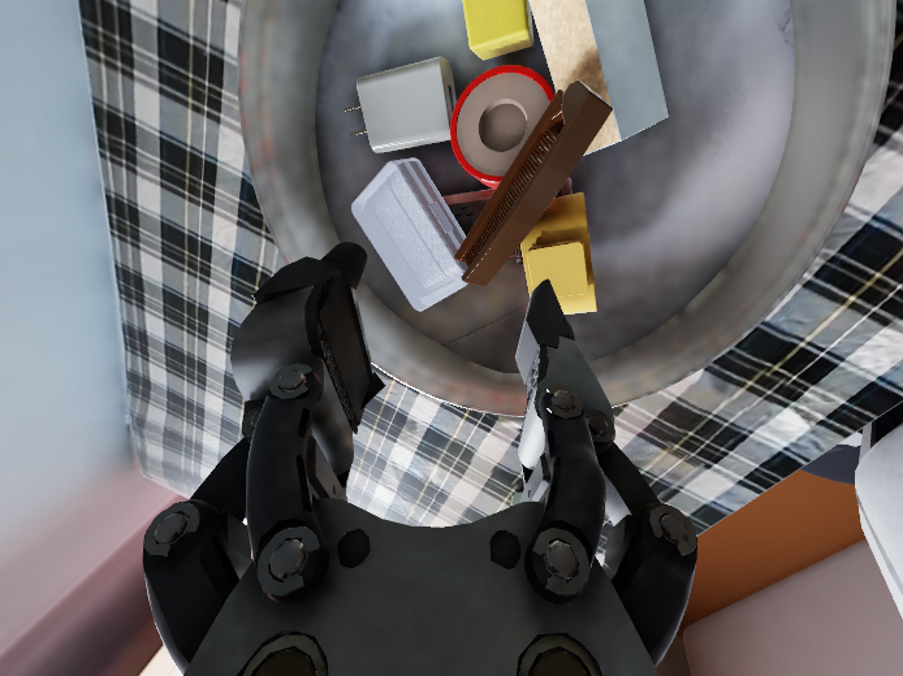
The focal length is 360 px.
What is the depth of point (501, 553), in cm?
6.2
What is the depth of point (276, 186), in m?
0.20
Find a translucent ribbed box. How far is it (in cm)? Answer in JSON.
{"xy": [396, 206], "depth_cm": 20.3}
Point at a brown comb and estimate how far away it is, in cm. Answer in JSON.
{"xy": [552, 163], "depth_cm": 14.2}
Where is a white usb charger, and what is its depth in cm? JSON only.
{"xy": [397, 108], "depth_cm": 19.0}
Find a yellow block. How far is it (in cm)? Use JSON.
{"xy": [491, 30], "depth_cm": 16.0}
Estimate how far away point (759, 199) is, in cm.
18.1
